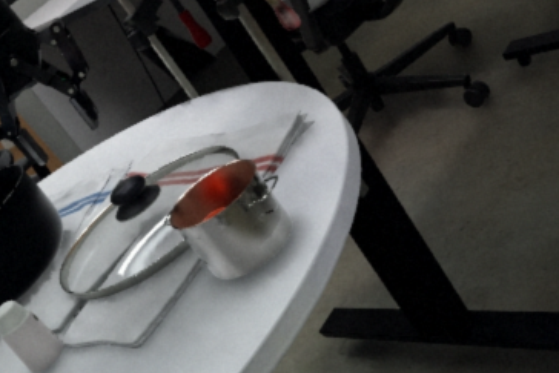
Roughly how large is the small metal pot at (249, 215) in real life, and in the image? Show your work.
Physical size ~ 10.1 cm
Opposite edges: (198, 256), (277, 175)
Size in the image = sqrt((277 - 198)**2 + (256 - 175)**2) = 113 px
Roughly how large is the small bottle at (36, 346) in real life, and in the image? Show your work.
Physical size ~ 5.0 cm
Opposite edges: (18, 328), (53, 363)
Size in the image = sqrt((53 - 18)**2 + (363 - 328)**2) = 49 px
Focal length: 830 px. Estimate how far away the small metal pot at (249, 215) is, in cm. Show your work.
Depth = focal length * physical size / size in the image = 830 * 10.1 / 113 = 74.2 cm
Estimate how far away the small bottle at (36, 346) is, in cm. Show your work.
Depth = focal length * physical size / size in the image = 830 * 5.0 / 49 = 84.7 cm
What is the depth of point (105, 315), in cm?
82.2
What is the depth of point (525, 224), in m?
1.73
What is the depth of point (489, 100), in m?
2.23
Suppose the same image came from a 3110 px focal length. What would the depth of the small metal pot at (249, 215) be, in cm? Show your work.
Depth = focal length * physical size / size in the image = 3110 * 10.1 / 113 = 278.0 cm
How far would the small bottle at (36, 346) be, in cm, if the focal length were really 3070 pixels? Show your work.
Depth = focal length * physical size / size in the image = 3070 * 5.0 / 49 = 313.3 cm
